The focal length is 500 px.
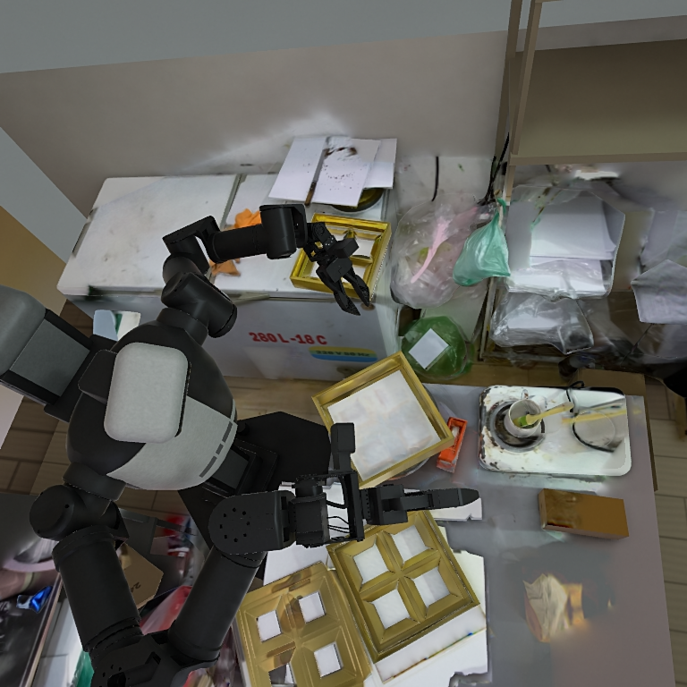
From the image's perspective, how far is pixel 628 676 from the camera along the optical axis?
1.049 metres

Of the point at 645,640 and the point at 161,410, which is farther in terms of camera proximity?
the point at 645,640

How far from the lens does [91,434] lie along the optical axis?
0.871 m

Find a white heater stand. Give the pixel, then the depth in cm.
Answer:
(597,413), 126.1 cm

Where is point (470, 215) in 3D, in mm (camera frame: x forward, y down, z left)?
(1808, -464, -461)

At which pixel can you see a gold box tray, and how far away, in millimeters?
(355, 606), 1125 millimeters

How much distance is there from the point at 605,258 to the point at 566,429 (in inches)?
25.32

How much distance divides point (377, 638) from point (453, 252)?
1.239 metres

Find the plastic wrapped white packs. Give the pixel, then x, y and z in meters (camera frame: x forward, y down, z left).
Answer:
(579, 245), at (1.601, -0.314, -0.755)

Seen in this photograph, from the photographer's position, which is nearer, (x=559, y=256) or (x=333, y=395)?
(x=333, y=395)

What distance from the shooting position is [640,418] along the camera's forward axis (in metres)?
1.276

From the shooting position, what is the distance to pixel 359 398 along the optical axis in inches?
51.47

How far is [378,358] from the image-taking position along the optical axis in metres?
1.980

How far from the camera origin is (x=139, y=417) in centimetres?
75.7

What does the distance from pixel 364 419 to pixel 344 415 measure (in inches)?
2.10

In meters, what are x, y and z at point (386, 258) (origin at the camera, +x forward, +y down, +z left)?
(1.809, -0.309, -0.157)

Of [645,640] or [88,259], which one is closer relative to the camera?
[645,640]

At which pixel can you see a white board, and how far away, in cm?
(335,183), 161.6 cm

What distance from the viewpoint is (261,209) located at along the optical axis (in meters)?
1.197

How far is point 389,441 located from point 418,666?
49.3cm

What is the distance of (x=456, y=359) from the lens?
6.777ft
